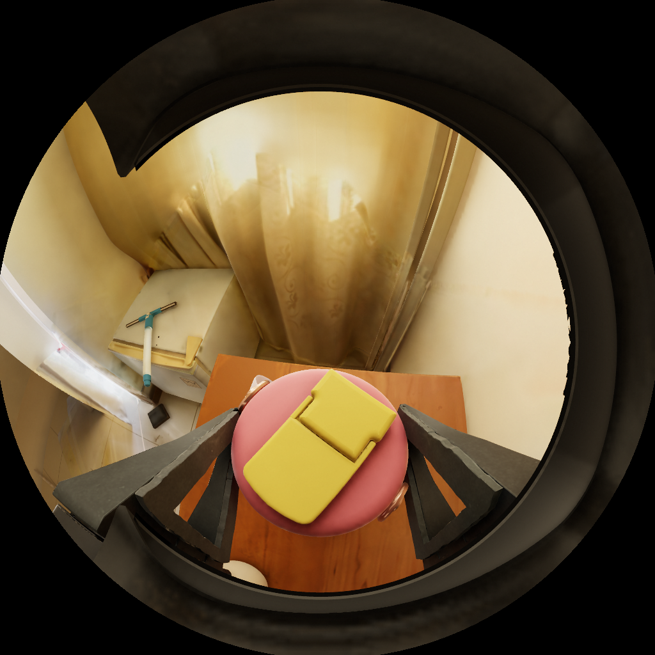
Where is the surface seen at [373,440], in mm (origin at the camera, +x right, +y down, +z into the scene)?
(15, 37, 67)

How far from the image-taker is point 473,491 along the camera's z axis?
3.5 centimetres

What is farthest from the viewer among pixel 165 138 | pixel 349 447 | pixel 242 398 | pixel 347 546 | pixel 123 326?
pixel 123 326

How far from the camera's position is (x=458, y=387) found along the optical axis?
35.1 centimetres

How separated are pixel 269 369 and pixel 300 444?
1.043 ft

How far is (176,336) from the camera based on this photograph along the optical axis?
0.628 meters

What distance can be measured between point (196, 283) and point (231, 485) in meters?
0.869

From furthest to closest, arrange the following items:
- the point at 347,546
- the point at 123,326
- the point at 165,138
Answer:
1. the point at 123,326
2. the point at 347,546
3. the point at 165,138

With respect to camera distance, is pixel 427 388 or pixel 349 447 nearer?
pixel 349 447

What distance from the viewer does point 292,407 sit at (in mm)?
78

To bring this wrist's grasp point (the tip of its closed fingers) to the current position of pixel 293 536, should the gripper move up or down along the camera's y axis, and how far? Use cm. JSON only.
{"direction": "down", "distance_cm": 24.7}

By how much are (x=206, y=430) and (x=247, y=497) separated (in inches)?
1.12

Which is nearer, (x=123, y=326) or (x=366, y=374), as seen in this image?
(x=366, y=374)

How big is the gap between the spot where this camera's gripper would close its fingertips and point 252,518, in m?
0.284

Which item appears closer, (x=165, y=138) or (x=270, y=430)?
(x=165, y=138)

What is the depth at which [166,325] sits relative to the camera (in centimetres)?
65.2

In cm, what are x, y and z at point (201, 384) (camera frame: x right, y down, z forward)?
(-40.7, 18.5, 64.7)

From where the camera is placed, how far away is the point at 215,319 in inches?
27.14

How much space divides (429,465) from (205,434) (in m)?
0.339

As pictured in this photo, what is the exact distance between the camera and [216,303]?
2.317 feet

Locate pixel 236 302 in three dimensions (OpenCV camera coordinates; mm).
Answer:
(-354, -98, 836)

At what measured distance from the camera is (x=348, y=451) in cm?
6.3

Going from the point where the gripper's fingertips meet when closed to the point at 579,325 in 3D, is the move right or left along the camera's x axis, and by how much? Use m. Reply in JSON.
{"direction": "right", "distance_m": 0.020}

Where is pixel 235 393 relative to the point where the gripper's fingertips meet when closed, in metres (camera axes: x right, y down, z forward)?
(-0.147, 0.066, 0.247)

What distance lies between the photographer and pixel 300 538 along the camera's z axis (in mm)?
217

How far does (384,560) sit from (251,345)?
3.264ft

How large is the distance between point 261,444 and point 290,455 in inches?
0.54
